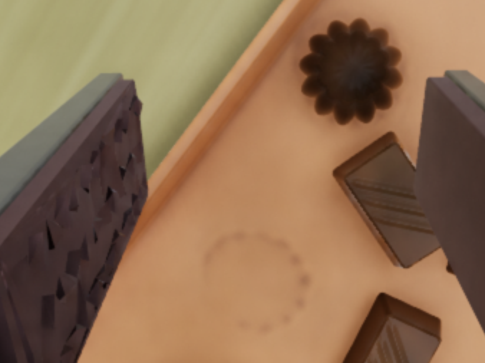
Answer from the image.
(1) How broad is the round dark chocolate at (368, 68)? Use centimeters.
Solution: Around 2.4 cm across.
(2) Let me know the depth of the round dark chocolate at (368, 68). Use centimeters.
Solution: Maybe 15.7 cm.
